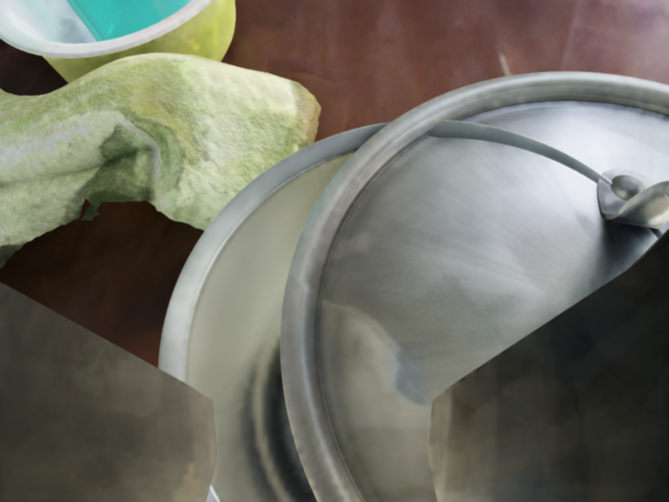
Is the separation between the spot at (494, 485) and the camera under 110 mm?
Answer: yes
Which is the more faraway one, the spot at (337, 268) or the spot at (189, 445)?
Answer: the spot at (337, 268)
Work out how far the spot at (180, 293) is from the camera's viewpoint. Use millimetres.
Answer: around 187 mm
